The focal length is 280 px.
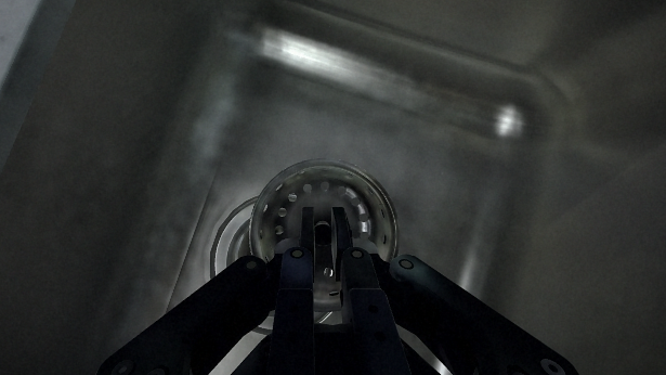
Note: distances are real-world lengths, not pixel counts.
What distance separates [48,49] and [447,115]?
0.265 m

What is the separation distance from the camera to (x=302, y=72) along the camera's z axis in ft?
0.801

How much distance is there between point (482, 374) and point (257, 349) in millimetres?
65

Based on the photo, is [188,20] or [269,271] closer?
[269,271]

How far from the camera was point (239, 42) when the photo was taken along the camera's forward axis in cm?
23.2

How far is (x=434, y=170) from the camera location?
0.833 ft

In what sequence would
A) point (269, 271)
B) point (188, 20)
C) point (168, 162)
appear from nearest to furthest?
point (269, 271), point (188, 20), point (168, 162)

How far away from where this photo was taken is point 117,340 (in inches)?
8.18

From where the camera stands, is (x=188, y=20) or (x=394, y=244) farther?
(x=188, y=20)

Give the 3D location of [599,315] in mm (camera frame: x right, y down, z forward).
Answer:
(140, 67, 165)

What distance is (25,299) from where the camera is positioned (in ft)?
0.415

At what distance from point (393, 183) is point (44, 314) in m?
0.248

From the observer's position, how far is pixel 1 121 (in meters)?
0.085

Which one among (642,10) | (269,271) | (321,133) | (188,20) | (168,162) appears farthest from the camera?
(321,133)

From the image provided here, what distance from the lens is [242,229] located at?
237mm

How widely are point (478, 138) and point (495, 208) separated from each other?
2.49 inches

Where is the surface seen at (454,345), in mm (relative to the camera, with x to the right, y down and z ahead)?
(42, 56, 106)

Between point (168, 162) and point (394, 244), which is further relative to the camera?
point (168, 162)

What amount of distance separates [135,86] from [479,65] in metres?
0.244

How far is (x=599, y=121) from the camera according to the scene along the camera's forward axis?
19.6 centimetres

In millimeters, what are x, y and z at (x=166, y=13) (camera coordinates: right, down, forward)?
(-104, -107, 156)

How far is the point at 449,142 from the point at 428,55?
7.7 cm

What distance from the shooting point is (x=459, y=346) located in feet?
0.350
